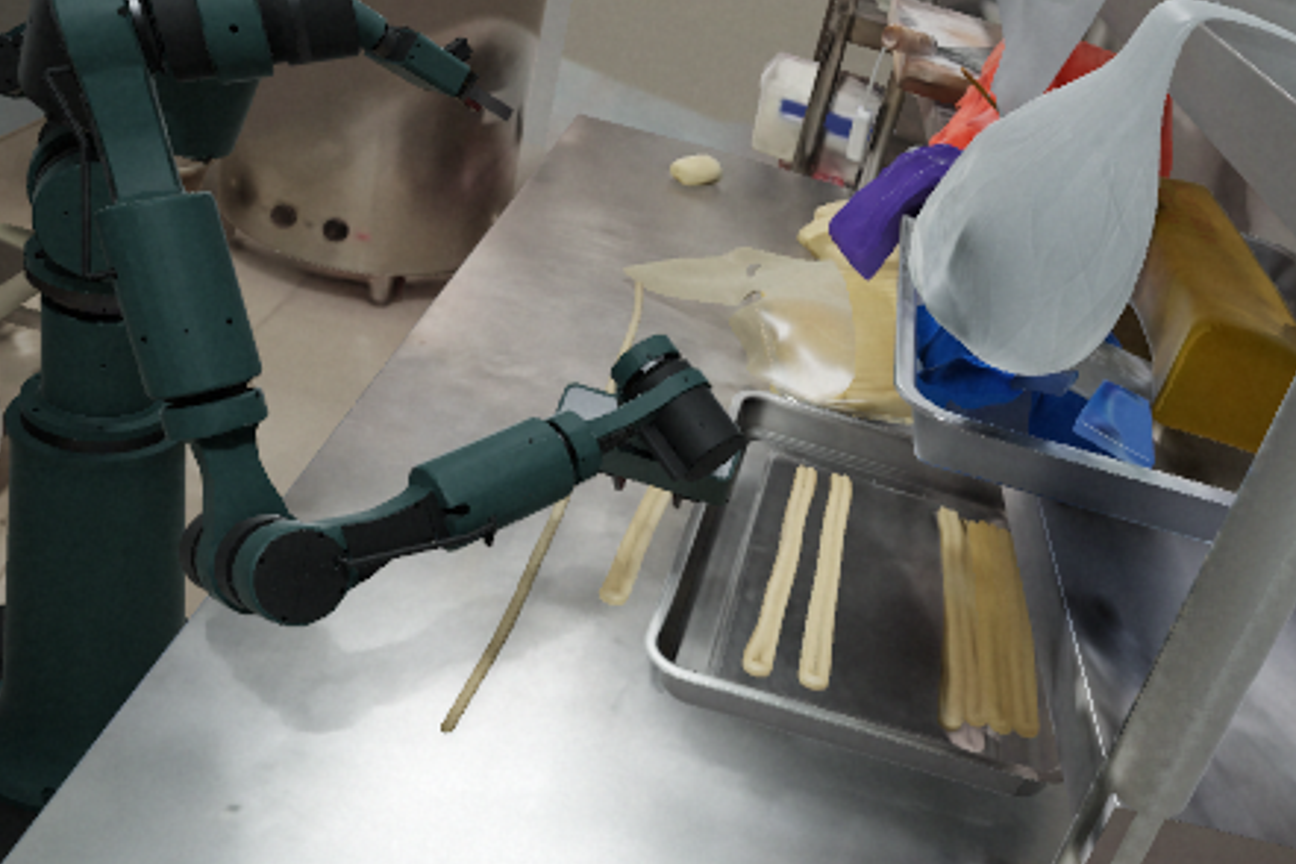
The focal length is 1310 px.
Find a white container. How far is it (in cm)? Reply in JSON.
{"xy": [780, 107], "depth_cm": 232.6}
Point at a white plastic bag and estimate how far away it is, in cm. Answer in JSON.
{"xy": [1035, 286], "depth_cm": 69.2}
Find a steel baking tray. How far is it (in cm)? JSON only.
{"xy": [871, 624], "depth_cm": 114.9}
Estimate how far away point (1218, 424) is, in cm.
85.5
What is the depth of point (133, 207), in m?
0.735
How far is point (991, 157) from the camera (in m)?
0.752
